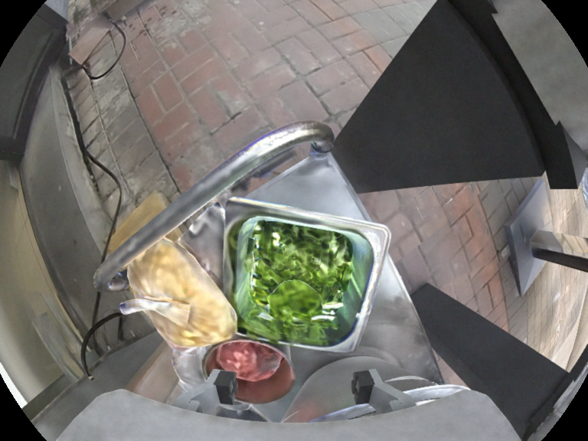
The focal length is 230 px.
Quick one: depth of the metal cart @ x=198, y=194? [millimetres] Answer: 165
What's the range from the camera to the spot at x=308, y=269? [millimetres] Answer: 251
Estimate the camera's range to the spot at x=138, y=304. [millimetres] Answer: 180
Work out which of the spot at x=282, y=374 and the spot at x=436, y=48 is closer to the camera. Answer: spot at x=436, y=48
